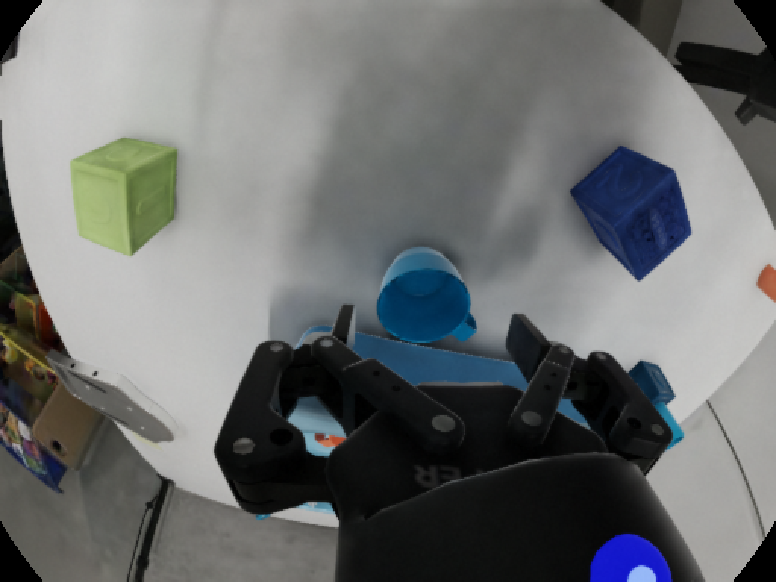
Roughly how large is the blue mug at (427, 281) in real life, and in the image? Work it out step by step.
Actual span ≈ 6.0 cm
Edge pixels: (427, 247), (427, 342)
Span in the image = 342 - 247 = 95 px
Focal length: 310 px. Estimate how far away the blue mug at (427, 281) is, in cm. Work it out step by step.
Distance = focal length * actual span / span in the image = 310 * 6.0 / 95 = 19.6 cm
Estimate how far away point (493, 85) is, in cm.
13.8
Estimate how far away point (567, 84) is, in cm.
13.1
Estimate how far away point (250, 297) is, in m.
0.228
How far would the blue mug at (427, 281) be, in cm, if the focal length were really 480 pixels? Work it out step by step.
Distance = focal length * actual span / span in the image = 480 * 6.0 / 95 = 30.3 cm
